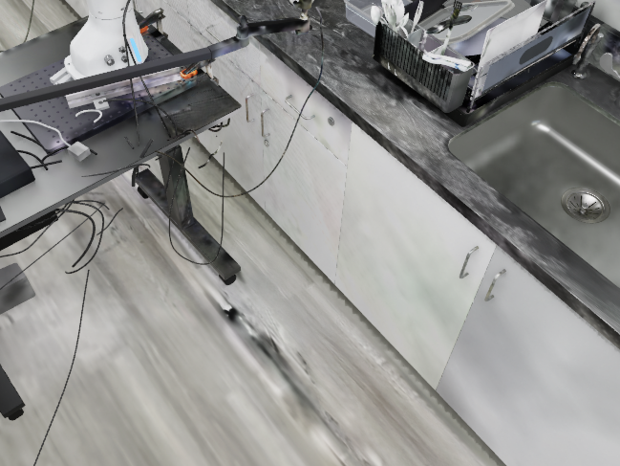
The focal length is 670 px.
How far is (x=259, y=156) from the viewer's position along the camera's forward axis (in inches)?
88.40

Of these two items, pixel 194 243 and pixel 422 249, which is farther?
pixel 194 243

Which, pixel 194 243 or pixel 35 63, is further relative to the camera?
pixel 194 243

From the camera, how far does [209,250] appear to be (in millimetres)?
2359

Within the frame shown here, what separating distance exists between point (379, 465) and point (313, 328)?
50.4 cm

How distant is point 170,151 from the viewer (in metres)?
2.13

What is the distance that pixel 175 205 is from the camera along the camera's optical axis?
233.3cm

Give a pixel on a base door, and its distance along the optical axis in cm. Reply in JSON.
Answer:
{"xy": [304, 195], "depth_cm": 210.9}

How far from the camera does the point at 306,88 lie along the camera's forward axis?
179.0 centimetres

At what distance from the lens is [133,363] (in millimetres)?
2161

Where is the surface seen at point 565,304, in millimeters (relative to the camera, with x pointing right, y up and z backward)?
(511, -145, -1371)

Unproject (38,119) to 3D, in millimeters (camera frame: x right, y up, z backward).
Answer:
(-708, 297, -1731)

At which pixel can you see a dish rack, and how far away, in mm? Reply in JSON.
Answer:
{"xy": [544, 61], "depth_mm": 1753}

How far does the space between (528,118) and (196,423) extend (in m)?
1.30

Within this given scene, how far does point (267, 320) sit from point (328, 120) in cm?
80.7

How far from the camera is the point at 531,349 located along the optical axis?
60.33 inches

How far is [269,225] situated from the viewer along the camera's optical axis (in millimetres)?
2540

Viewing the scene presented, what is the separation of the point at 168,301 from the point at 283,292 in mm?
403

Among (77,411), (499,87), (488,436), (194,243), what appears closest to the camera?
(499,87)
